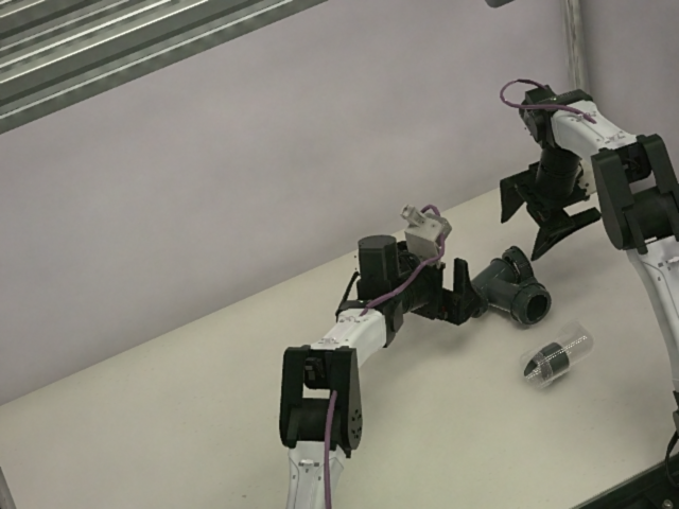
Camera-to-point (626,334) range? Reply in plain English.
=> That's 6.7 feet.
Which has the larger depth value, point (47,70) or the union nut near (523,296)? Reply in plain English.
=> The union nut near (523,296) is further.
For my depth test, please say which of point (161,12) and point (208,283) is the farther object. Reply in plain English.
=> Point (208,283) is further.
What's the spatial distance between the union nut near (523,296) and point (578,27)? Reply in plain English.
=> I get 1.7 feet.
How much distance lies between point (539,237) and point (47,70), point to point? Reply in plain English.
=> Looks like 4.5 feet.
